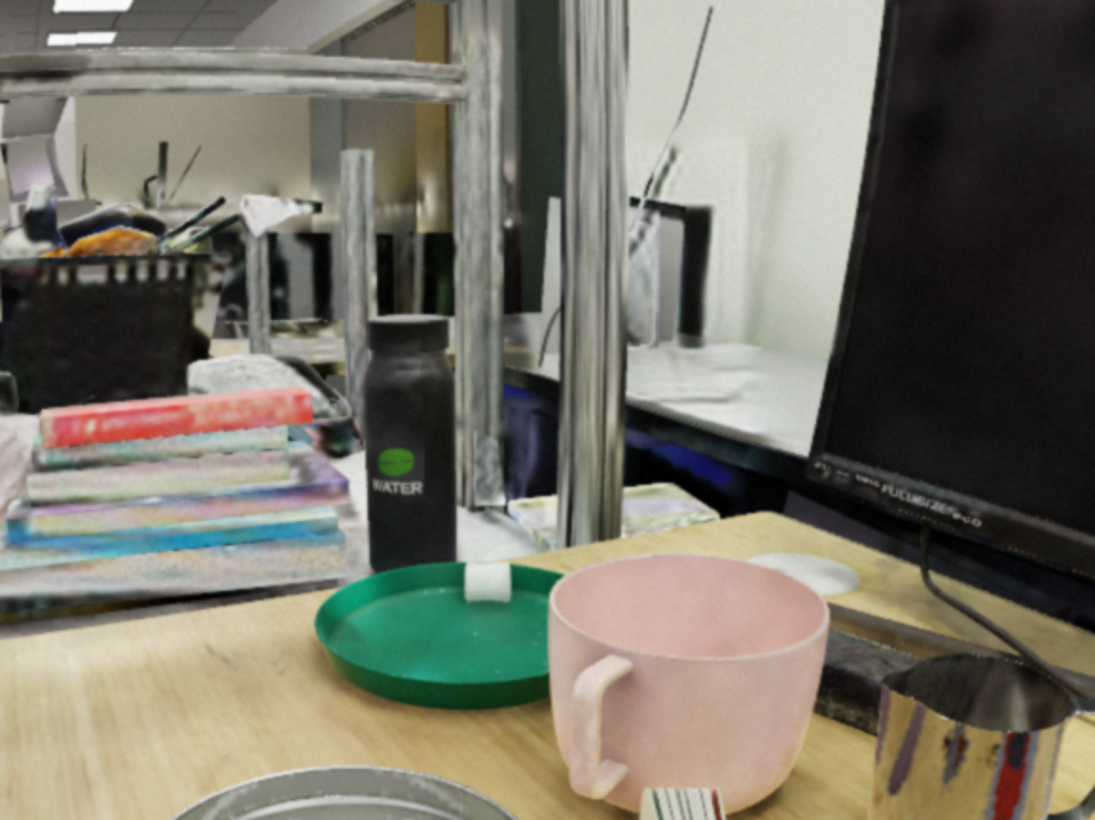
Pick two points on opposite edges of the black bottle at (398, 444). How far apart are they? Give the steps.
True size ≈ 7.8 cm
Endpoints: (366, 444), (456, 444)
Apparent size = 456 − 366 = 90 px
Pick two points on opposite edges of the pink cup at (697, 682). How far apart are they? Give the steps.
True size ≈ 11.6 cm
Endpoints: (549, 680), (817, 685)
Apparent size = √((817 − 549)² + (685 − 680)²) = 268 px
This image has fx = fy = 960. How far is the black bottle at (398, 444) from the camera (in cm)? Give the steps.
Depth = focal length × true size ÷ apparent size = 960 × 7.8 ÷ 90 = 83.2 cm
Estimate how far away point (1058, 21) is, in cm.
50.1
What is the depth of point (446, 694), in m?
0.496
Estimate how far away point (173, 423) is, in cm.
74.5
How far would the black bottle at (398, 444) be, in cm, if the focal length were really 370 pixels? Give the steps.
Depth = focal length × true size ÷ apparent size = 370 × 7.8 ÷ 90 = 32.1 cm
